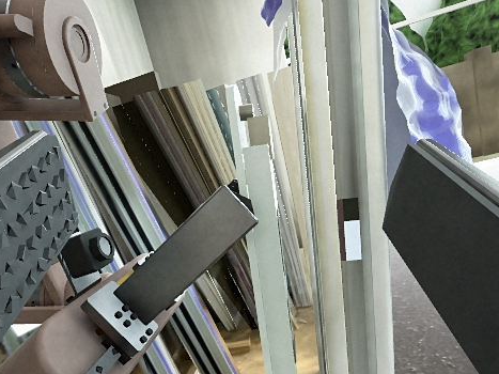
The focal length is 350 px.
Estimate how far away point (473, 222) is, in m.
0.062
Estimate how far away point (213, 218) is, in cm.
17.8
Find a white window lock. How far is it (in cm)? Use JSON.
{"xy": [248, 166], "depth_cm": 18.0}
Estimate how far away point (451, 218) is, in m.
0.068
